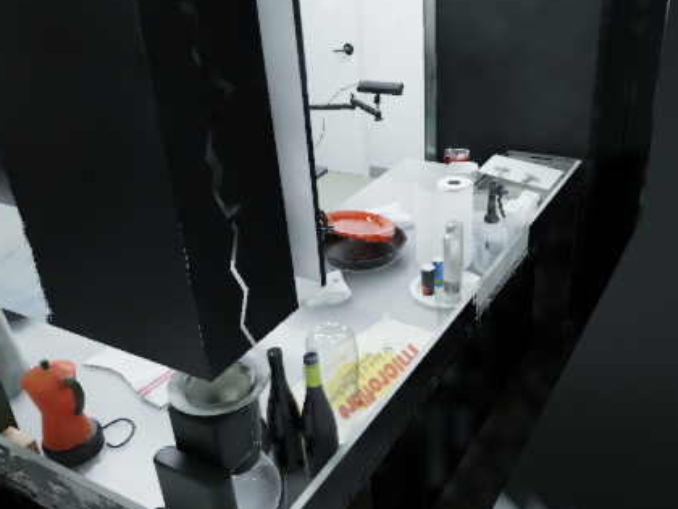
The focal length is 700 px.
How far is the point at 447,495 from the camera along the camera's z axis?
2599 millimetres

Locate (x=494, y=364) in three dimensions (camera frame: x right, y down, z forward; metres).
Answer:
(0.619, 0.436, 2.741)

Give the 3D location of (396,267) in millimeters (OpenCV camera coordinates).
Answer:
(189, 43, 2276)

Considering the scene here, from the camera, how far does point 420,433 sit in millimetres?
2176

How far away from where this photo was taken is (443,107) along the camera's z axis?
3047 millimetres

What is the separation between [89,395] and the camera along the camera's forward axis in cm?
180.8

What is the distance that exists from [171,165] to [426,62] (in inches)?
91.96

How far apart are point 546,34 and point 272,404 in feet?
6.375

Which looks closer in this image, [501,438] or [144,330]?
[144,330]

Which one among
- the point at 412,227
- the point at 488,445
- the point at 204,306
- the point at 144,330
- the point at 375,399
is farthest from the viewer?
the point at 488,445

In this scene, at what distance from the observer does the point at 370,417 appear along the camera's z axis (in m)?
1.493

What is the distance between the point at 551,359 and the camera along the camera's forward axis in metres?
3.162

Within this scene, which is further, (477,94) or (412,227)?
(477,94)

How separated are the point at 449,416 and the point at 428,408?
22.5 centimetres

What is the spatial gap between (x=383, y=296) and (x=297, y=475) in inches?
29.42

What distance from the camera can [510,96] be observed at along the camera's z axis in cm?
285.6

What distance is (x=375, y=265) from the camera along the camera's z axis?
2236 mm
